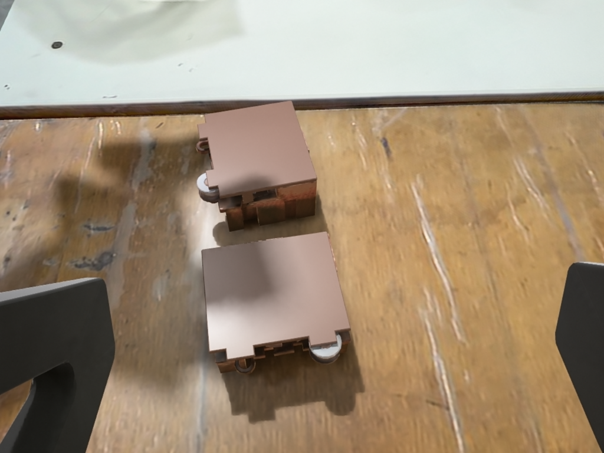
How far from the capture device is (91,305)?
3.00 inches

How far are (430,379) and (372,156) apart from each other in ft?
0.43

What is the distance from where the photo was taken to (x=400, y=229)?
0.28 meters

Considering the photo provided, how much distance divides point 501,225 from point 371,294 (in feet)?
0.27

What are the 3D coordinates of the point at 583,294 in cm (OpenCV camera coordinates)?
(4.1, 1.0, 7.6)

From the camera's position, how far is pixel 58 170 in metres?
0.30

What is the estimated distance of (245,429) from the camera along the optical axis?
21.9cm

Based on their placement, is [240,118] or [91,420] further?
[240,118]

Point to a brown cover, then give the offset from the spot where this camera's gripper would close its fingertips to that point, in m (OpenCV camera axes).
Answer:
(239, 148), offset (-0.037, -0.053, 0.183)

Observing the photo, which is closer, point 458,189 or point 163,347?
point 163,347

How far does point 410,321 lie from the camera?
0.25 meters

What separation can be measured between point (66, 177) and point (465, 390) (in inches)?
9.32

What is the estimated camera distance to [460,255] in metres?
0.27

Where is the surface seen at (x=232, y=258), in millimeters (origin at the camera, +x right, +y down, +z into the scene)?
(-31, 14, 229)

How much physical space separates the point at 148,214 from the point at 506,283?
0.617 feet

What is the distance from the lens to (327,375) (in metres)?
0.23

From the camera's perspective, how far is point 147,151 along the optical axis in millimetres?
307

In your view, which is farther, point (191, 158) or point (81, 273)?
point (191, 158)
